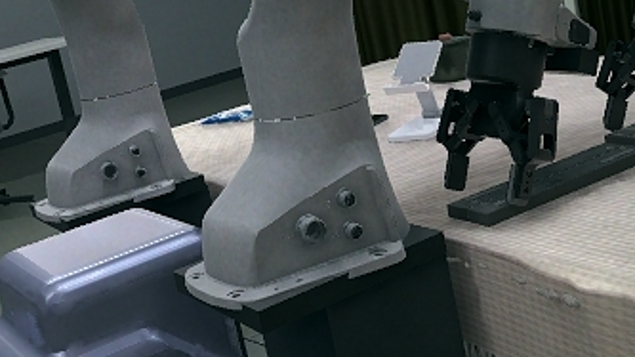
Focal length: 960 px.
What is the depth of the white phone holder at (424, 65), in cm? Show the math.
True size ≈ 6.9 cm
Edges: (383, 91), (432, 91)
Size in the image = 432 - 383 = 49 px
Depth = focal length · true size / size in the image = 960 · 6.9 / 49 = 135.2 cm
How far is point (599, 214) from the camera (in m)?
0.89
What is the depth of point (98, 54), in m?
1.29
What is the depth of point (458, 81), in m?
1.65
